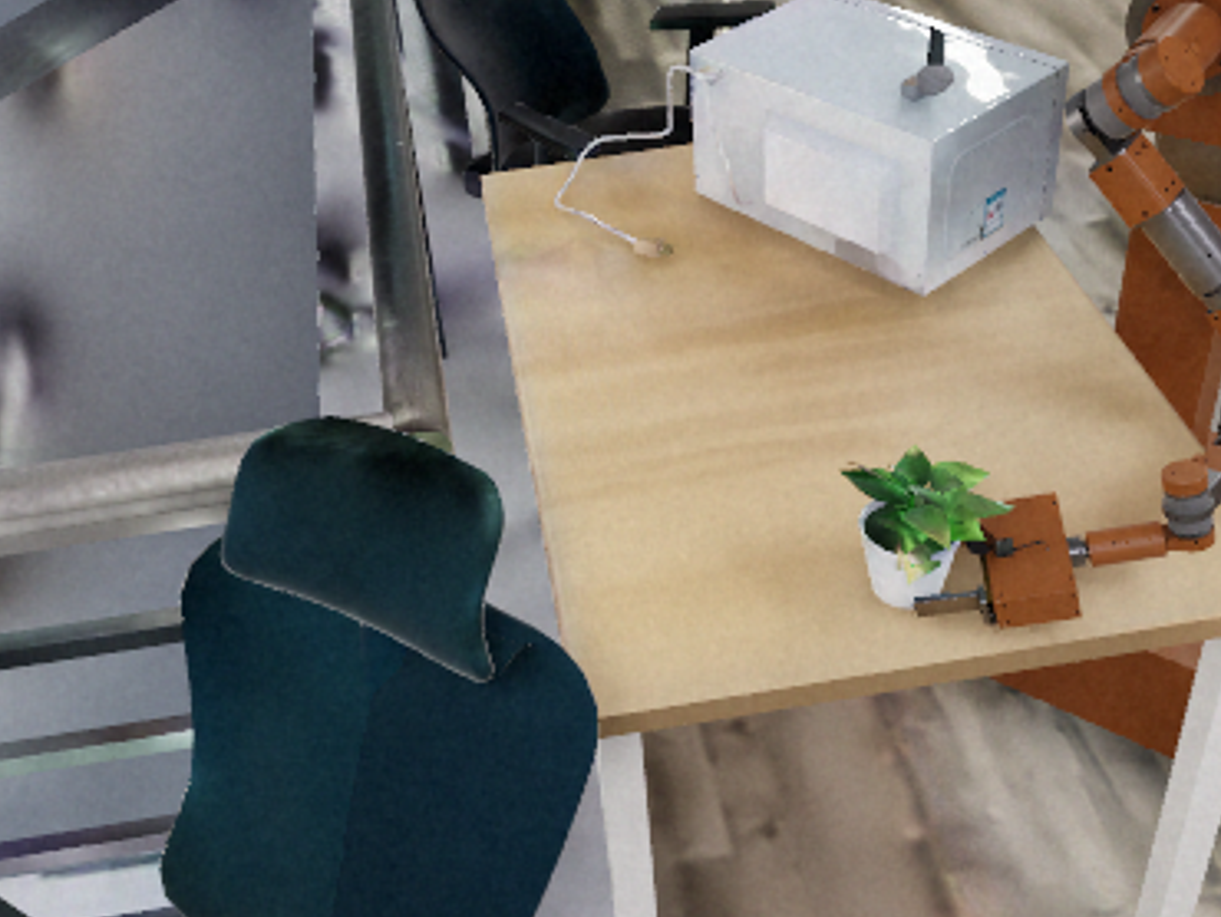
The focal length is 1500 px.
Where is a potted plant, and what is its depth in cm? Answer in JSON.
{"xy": [902, 529], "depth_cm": 159.2}
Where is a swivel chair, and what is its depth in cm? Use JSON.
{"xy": [348, 875], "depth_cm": 158.7}
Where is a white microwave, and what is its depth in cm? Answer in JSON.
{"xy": [829, 146], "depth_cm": 211.5}
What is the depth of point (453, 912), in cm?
151.3
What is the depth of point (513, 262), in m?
2.34
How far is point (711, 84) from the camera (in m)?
2.23
